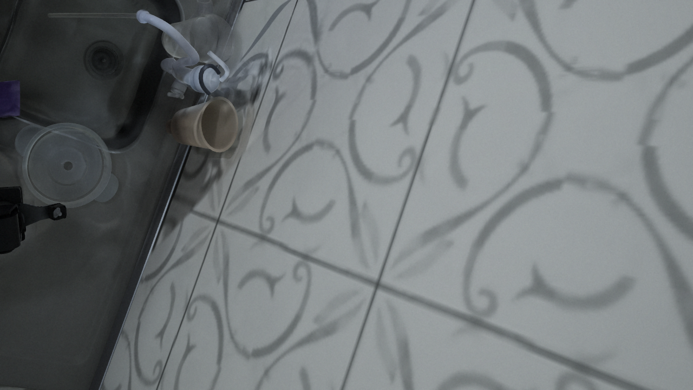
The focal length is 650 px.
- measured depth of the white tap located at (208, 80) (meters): 1.29
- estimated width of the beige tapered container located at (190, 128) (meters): 0.14
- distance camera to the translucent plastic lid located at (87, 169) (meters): 1.51
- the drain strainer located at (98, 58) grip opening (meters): 0.07
